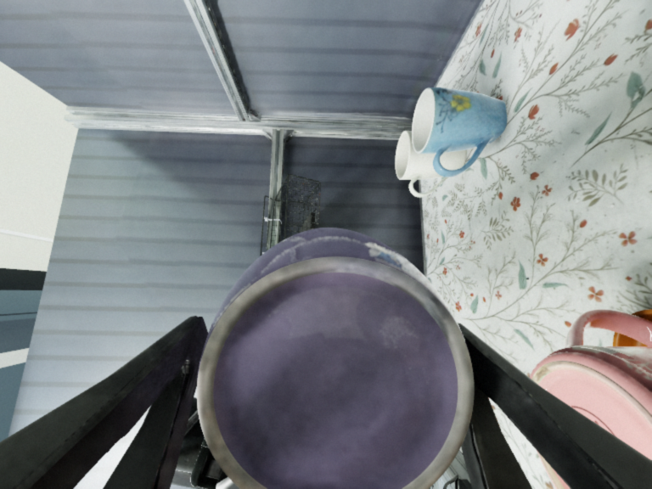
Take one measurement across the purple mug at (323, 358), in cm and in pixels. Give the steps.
Physical size: about 7.0 cm
Edges: (200, 358), (470, 358)
Size in the image = 470 - 200 = 270 px
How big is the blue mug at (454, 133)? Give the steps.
Physical size: about 11.7 cm
Edges: (411, 126), (494, 140)
Size in the image = sqrt((494 - 411)^2 + (140 - 126)^2) = 84 px
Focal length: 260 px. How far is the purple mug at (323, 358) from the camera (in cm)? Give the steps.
Depth = focal length * physical size / size in the image = 260 * 7.0 / 270 = 6.7 cm
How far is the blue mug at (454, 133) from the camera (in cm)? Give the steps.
Depth = focal length * physical size / size in the image = 260 * 11.7 / 84 = 36.2 cm
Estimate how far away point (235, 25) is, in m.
0.482
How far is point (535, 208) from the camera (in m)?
0.302
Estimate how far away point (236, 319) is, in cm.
6.8
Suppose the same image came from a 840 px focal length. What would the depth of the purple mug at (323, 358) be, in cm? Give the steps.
Depth = focal length * physical size / size in the image = 840 * 7.0 / 270 = 21.8 cm
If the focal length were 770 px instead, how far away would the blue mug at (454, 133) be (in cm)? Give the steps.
Depth = focal length * physical size / size in the image = 770 * 11.7 / 84 = 107.2 cm
